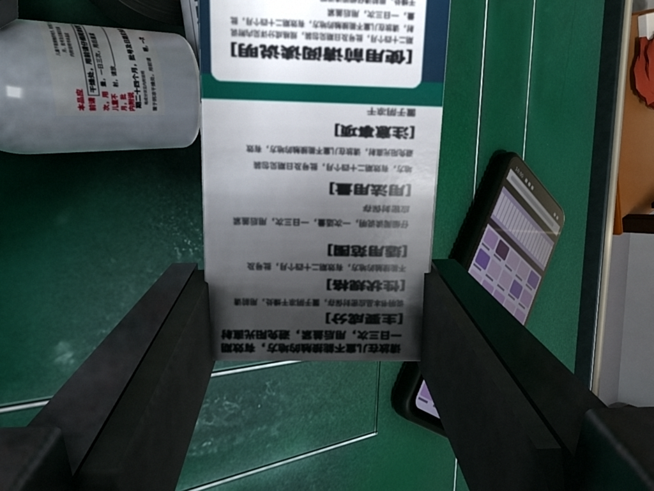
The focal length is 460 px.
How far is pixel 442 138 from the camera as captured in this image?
0.25m

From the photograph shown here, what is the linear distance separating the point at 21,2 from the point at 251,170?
0.12 m

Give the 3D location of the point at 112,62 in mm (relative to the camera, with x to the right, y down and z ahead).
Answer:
(-57, -49, 122)

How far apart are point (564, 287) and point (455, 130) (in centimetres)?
16.0

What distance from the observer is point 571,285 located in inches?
13.37

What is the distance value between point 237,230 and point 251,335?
0.054 feet

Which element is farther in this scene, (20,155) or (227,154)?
(20,155)

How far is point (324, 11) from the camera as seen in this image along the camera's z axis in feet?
0.20

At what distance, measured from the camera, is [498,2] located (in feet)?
0.87

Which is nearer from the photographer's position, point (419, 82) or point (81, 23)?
point (419, 82)

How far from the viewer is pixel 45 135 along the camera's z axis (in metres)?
0.12

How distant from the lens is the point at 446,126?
249mm

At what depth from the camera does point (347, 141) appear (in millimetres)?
66

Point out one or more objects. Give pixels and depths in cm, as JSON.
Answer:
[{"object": "white medicine carton", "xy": [278, 137], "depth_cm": 6.5}]

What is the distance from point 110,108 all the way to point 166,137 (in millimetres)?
19

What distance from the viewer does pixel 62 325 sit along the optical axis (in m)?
0.15

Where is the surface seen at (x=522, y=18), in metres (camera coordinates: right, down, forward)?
(0.119, -0.138, 0.280)

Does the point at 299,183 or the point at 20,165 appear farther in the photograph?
the point at 20,165
